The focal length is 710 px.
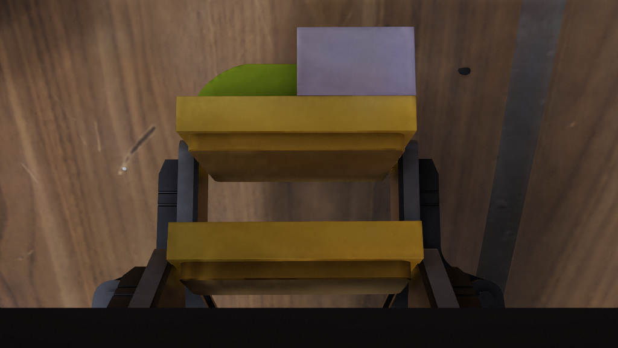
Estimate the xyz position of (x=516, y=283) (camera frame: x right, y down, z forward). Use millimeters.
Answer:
(126, 67, 432)

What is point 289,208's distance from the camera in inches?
15.63

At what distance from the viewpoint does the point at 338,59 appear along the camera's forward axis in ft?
0.625

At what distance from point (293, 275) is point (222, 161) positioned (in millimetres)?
46

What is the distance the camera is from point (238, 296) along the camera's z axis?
17.30 inches

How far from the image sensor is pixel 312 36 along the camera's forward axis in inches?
7.53

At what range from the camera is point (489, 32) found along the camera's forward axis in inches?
13.13

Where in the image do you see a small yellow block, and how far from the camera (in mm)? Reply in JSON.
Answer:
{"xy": [224, 251], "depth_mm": 176}

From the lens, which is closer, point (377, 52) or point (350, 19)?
point (377, 52)

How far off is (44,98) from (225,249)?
21.9cm

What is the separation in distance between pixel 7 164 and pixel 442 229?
243mm

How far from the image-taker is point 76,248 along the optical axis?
0.416 meters

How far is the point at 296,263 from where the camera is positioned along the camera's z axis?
17.8 centimetres

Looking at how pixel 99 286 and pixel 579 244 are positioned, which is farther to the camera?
pixel 579 244

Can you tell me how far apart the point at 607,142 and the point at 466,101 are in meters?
0.080

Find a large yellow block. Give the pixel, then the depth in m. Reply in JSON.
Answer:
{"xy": [349, 151], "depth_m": 0.192}

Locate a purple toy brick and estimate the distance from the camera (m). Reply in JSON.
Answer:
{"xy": [329, 65], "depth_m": 0.190}

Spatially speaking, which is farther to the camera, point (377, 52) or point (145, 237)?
point (145, 237)

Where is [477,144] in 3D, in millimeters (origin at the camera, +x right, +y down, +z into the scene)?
(88, -15, 371)

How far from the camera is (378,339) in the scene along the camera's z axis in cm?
3.3
